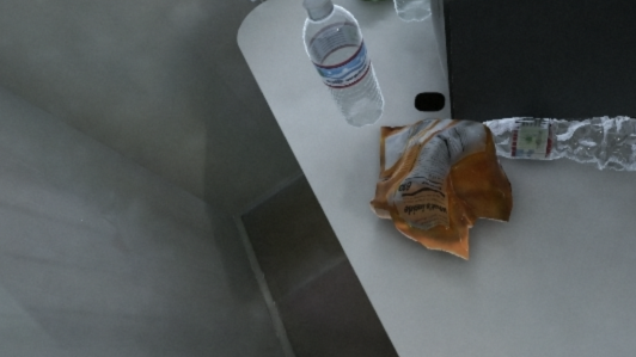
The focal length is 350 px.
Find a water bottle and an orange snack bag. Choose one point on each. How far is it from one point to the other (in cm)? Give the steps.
Water bottle: pixel (343, 35), depth ≈ 35.5 cm
Orange snack bag: pixel (427, 164), depth ≈ 35.5 cm
Gap across the image ≈ 15.6 cm
Depth gap = 35.5 − 35.5 = 0.0 cm
Straight-line distance = √(gap across the image² + depth gap²) = √(15.6² + 0.0²) = 15.6 cm
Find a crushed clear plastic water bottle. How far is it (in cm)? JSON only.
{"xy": [550, 135], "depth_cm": 36.3}
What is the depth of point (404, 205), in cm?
36.5
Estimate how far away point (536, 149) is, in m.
0.372
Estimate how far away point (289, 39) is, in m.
0.624
